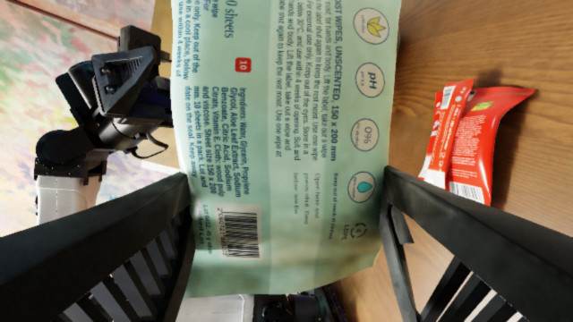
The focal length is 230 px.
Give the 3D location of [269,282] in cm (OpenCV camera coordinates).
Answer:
(-0.6, 4.5, 8.7)

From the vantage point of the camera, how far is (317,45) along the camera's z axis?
7.0cm

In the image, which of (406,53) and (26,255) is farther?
(406,53)

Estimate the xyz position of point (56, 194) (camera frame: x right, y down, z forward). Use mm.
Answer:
(-315, 46, 317)

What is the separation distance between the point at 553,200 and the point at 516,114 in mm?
103

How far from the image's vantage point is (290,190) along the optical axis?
72 mm

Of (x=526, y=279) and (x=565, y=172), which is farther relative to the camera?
(x=565, y=172)

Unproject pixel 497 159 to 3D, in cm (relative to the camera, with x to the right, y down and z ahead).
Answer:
(24.4, -0.2, 26.8)

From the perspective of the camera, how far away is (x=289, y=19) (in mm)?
69

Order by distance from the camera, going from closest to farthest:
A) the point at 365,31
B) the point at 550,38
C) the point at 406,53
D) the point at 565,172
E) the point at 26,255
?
1. the point at 26,255
2. the point at 365,31
3. the point at 565,172
4. the point at 550,38
5. the point at 406,53

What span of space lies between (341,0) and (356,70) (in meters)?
0.023

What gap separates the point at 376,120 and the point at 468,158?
0.266m

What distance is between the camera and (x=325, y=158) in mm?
73

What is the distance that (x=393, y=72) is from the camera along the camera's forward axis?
3.09 inches

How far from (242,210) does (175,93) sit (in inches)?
1.65

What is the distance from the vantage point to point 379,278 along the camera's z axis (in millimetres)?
387

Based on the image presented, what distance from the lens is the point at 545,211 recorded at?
21.7cm

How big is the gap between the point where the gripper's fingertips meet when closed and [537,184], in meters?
0.283

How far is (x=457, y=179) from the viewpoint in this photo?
0.940 feet

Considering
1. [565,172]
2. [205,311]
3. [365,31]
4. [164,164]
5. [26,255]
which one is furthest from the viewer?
[164,164]

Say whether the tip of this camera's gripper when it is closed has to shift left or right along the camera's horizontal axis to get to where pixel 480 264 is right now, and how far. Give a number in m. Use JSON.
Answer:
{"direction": "right", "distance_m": 0.034}

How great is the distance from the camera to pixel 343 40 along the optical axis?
0.071 meters

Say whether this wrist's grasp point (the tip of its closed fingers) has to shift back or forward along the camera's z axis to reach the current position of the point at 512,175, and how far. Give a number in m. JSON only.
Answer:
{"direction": "forward", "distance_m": 0.159}

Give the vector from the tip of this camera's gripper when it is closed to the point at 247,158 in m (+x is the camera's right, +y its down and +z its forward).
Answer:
(-0.012, -0.009, -0.020)

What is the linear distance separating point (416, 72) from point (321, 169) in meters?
0.466

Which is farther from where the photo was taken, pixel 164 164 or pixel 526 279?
pixel 164 164

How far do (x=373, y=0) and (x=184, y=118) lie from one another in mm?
72
